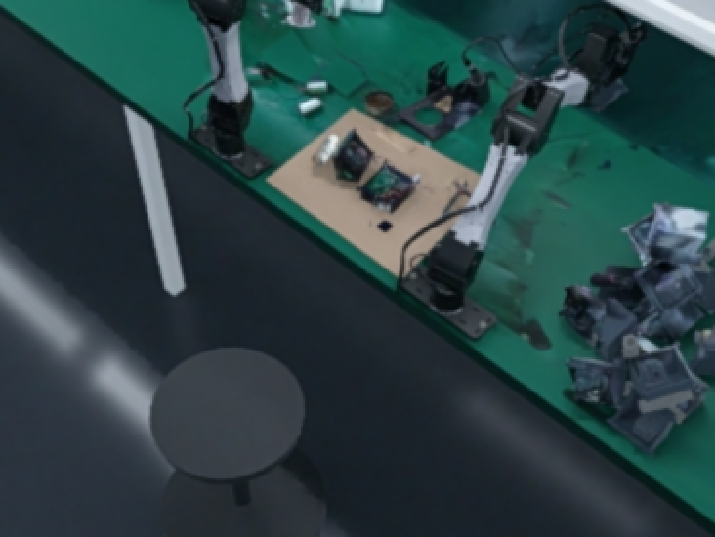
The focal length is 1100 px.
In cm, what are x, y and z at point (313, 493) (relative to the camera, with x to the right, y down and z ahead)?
(-10.7, 54.9, 265.8)

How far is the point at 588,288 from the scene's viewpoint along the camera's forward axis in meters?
2.08

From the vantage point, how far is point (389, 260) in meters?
2.20

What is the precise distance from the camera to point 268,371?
93.96 inches

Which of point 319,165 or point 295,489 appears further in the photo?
point 295,489

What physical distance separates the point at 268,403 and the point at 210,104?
645 mm

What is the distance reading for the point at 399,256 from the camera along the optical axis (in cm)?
220.6

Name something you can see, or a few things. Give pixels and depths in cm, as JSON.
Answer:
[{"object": "open grey housing", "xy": [590, 377], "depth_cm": 192.4}, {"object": "black stand", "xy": [469, 100], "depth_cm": 242.5}]

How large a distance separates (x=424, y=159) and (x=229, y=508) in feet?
3.13

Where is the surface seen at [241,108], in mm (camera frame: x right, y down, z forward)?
(-241, -332, 2293)

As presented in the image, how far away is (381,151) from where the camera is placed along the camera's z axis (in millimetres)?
2400

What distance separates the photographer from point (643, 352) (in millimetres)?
1942

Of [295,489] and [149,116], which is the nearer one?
[149,116]

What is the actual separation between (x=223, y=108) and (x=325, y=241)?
13.90 inches

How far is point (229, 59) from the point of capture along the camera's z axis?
219.6 centimetres

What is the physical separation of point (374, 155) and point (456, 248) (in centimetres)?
41.1

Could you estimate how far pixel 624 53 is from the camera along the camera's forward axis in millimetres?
2270

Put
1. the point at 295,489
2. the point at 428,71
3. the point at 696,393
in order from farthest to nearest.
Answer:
the point at 295,489
the point at 428,71
the point at 696,393
